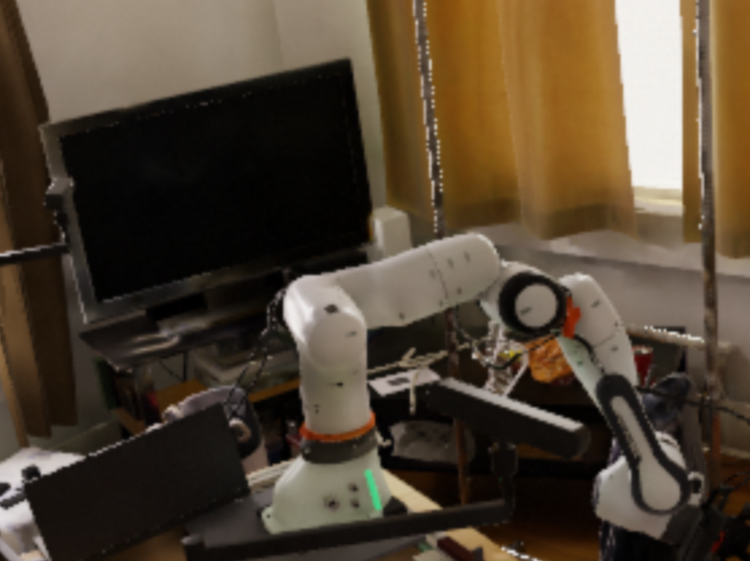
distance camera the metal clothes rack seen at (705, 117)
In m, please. 2.19
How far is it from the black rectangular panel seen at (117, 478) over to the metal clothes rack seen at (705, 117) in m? 1.19
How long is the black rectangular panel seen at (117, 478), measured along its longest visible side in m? 0.35
